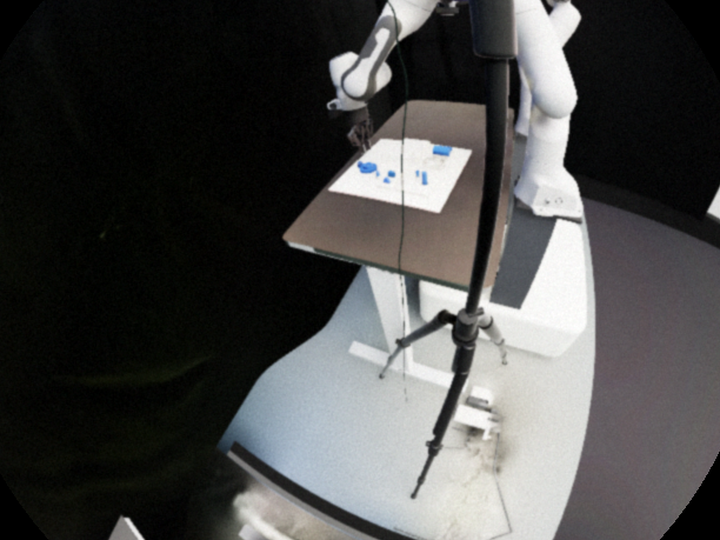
Calculate the distance from the point at [438, 348] to the point at [579, 344].
A. 31.5 in
B. 14.6 in
C. 21.4 in
Answer: A
Tell me how far it is between the light stand at [494, 22] and the point at [442, 353].
A. 116.3 in
B. 25.3 in
C. 54.2 in
D. 11.8 in
Answer: C
camera to the light stand at [494, 22] distance pls
A. 9.7 in
B. 35.1 in
C. 5.1 in
D. 18.5 in
Answer: C
From the camera's point of view, is the point at [432, 470] or the point at [438, 348] farther away?
A. the point at [438, 348]
B. the point at [432, 470]
Answer: A
Find the distance between the point at [428, 358] and the point at [432, 470].
A. 9.1 in
B. 33.6 in
C. 14.0 in
D. 21.7 in
Answer: D
In this picture, how far from the camera is the point at [579, 344]?
A. 45.4 in
B. 91.1 in
Answer: A
